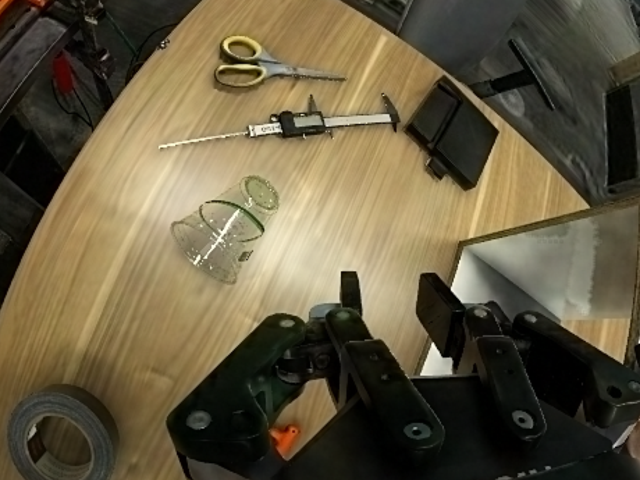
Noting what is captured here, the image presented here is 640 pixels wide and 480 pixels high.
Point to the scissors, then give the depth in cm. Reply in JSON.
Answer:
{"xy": [274, 70], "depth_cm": 49.2}

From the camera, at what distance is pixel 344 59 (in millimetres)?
553

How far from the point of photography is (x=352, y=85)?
0.55 m

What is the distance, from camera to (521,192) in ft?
2.13

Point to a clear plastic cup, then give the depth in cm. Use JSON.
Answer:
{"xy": [214, 224], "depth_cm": 35.8}

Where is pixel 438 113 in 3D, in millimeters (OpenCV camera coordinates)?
(190, -206, 571)

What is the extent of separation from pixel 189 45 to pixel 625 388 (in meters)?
0.57

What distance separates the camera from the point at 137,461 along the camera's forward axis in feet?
1.16

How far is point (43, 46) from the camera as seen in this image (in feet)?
0.90

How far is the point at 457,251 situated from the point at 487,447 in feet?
1.72

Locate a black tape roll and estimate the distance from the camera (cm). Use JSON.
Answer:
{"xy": [20, 448], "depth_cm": 26.7}

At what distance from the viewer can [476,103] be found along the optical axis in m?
0.65

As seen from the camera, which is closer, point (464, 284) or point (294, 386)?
point (294, 386)

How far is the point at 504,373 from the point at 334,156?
0.46m

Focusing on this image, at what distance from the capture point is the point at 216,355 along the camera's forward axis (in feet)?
1.35

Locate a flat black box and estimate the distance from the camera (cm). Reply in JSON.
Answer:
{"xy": [434, 124], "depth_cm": 56.1}

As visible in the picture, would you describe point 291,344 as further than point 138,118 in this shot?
No

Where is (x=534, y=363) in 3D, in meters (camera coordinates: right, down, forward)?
(0.082, 0.046, 0.122)

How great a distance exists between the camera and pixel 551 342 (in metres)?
0.11

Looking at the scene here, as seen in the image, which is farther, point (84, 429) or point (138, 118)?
point (138, 118)

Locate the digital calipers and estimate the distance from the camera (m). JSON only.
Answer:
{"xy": [301, 121], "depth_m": 0.489}

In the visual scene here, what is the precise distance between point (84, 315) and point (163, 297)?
0.320ft
